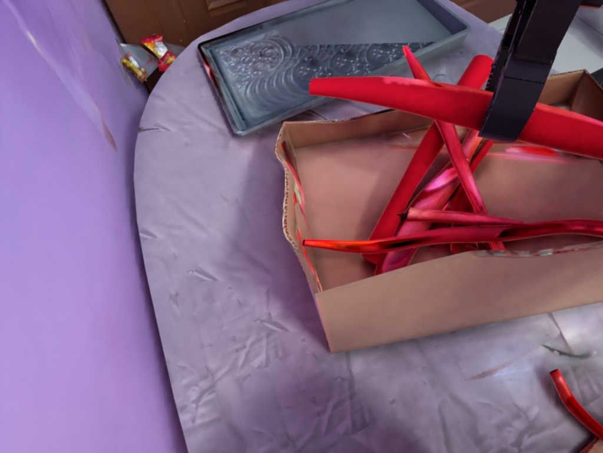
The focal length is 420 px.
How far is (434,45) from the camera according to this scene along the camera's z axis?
1.691 ft

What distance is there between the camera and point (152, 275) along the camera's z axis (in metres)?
0.414

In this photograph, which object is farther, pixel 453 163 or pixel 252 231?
pixel 252 231

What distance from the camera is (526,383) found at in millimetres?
328

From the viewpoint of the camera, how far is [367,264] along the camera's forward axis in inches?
15.39

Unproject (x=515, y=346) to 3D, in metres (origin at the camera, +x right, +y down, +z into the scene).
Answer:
(0.177, 0.099, 0.344)

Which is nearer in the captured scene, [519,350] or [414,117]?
[519,350]

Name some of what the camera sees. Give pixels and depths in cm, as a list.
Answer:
- long red tube (457, 105): 33.8 cm

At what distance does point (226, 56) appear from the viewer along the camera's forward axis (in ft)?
1.865

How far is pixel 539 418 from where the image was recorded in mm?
315

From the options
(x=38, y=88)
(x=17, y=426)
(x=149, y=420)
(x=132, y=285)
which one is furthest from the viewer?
(x=132, y=285)

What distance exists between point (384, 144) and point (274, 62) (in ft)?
0.652

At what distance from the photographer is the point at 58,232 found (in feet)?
0.968

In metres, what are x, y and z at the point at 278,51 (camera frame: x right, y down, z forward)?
(-0.032, -0.237, 0.565)

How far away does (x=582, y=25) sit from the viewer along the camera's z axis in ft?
4.485

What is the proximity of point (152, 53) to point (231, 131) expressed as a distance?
0.719m

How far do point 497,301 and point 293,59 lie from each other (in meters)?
0.404

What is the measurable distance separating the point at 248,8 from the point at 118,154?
706mm
